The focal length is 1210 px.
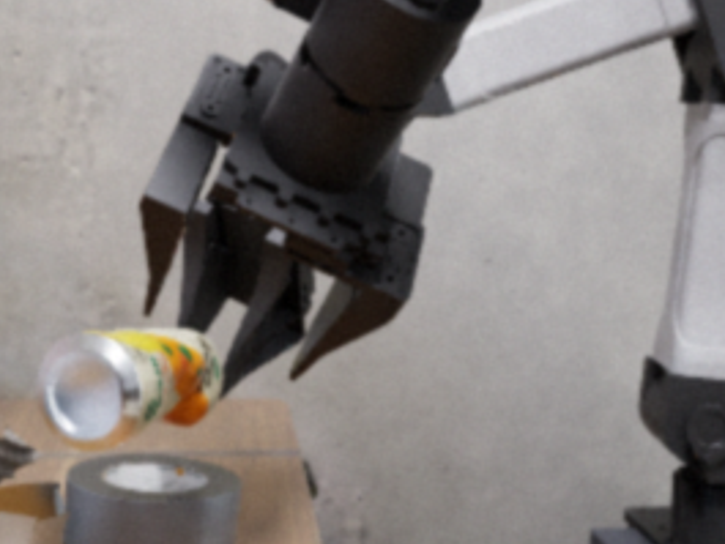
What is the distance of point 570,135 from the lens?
1.403m

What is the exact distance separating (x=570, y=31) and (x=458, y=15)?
0.409 meters

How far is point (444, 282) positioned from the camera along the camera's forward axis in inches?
55.34

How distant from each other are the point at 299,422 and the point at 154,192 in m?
0.907

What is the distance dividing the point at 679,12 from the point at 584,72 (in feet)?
1.806

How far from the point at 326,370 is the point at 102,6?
0.484 metres

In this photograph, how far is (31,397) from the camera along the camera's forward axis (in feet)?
4.470

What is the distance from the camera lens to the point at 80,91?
52.32 inches

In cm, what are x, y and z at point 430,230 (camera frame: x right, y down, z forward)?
(7.7, -4.7, 139.6)

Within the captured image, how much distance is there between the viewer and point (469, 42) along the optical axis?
849 mm

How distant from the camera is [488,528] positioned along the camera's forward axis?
1447mm

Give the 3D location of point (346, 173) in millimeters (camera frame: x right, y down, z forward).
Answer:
(-7, -43, 522)

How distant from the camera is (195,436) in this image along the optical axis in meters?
1.229

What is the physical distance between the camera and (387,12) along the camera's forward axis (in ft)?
1.503
